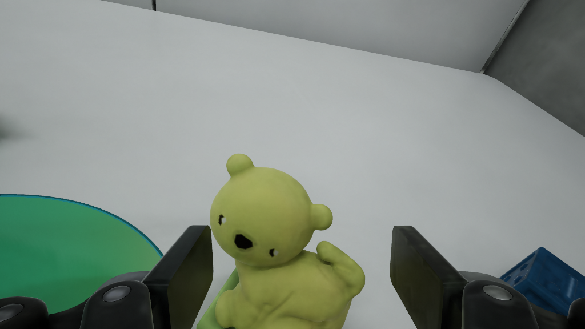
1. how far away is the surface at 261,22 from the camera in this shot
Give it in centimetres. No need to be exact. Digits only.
65
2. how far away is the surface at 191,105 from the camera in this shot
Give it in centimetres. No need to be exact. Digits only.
37
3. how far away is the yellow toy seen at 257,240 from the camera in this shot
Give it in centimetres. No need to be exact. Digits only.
12
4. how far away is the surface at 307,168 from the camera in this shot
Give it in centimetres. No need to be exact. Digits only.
34
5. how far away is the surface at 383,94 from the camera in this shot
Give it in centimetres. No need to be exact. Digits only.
57
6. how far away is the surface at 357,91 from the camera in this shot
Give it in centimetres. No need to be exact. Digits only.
55
